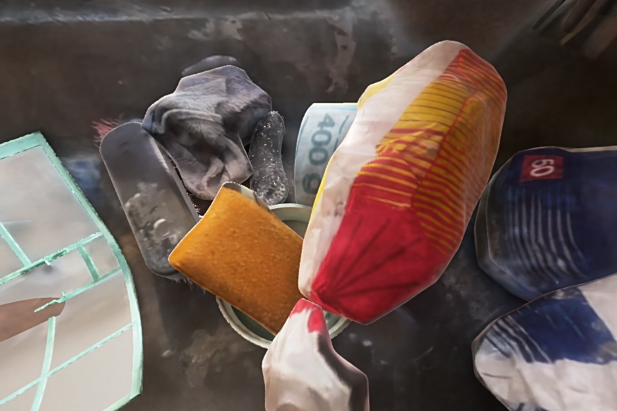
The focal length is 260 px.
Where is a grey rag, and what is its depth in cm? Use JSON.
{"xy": [187, 123], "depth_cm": 25.3}
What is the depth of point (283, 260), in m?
0.212
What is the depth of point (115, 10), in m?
0.254
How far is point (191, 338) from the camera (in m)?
0.256
